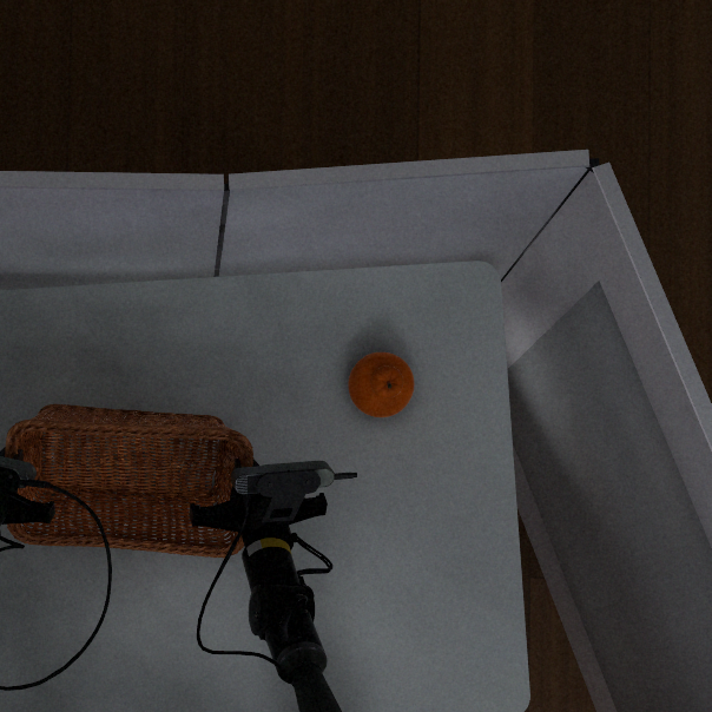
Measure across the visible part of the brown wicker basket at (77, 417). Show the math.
Physical size ≈ 17.6 cm
Edges: (120, 548), (133, 410)
Size in the image = √((133 - 120)² + (548 - 410)²) = 139 px
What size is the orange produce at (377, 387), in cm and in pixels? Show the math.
Physical size ≈ 8.3 cm
Edges: (357, 407), (404, 361)
Size in the image = √((404 - 357)² + (407 - 361)²) = 66 px
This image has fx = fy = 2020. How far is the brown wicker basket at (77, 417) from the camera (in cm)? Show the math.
Depth = focal length · physical size / size in the image = 2020 · 17.6 / 139 = 255.8 cm
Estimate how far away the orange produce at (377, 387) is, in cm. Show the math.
Depth = focal length · physical size / size in the image = 2020 · 8.3 / 66 = 254.0 cm
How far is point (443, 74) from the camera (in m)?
3.41
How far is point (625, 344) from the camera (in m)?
2.36
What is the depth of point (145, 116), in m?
3.41
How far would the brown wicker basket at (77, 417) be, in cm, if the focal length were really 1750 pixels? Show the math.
Depth = focal length · physical size / size in the image = 1750 · 17.6 / 139 = 221.6 cm
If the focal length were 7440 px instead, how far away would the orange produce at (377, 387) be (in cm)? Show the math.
Depth = focal length · physical size / size in the image = 7440 · 8.3 / 66 = 935.6 cm
